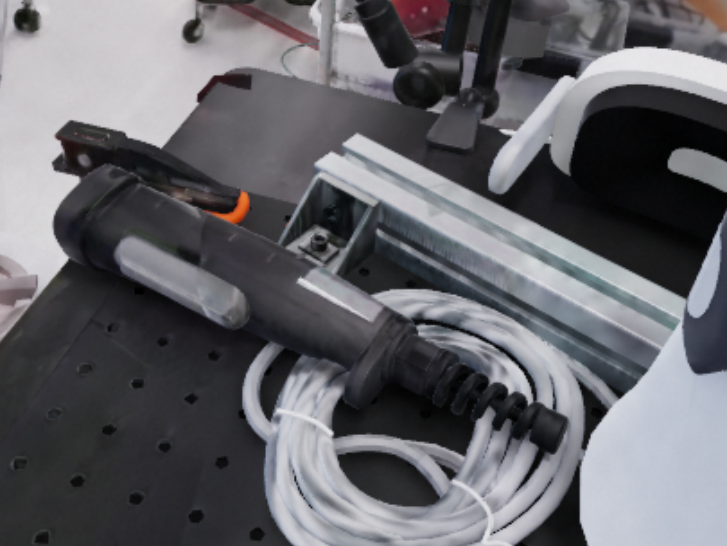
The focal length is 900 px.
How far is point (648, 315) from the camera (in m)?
0.433
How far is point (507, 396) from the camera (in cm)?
39.5
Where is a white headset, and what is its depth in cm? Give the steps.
Pixel: (645, 132)
Edge pixels: (624, 208), (660, 48)
Size in the image = √((660 − 624)² + (208 − 48)²) = 164 px
Physical size ≈ 9.7 cm
Distance = focal length × physical size ÷ size in the image = 900 × 9.7 ÷ 164 = 53.2 cm
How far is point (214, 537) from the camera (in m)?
0.348
